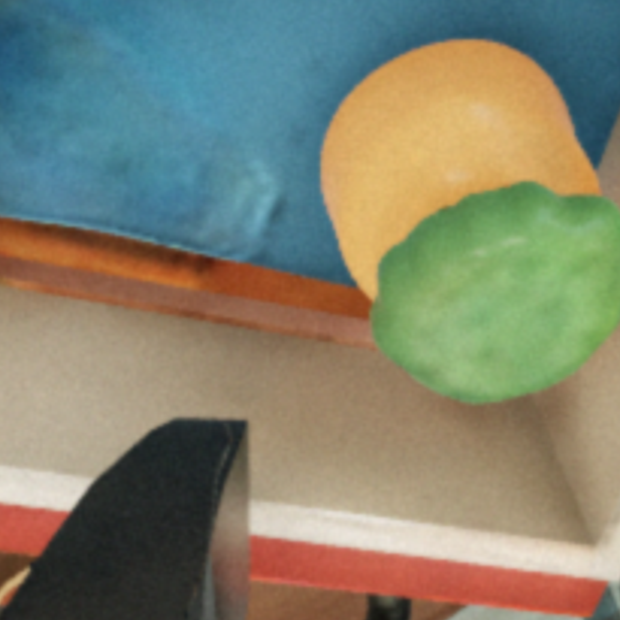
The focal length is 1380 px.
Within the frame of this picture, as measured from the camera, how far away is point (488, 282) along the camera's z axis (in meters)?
0.164

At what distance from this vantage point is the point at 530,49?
0.195 m

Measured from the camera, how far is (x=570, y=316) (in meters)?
0.168

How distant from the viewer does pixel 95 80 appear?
7.52 inches

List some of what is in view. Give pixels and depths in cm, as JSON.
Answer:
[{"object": "orange green toy", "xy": [430, 246], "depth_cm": 16.4}]

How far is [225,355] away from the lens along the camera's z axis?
0.671ft

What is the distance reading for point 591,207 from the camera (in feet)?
0.540

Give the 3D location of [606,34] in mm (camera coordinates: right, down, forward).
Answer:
(42, -38, 195)

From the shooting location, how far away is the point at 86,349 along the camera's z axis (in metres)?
0.196

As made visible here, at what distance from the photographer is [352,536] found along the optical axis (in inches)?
7.07
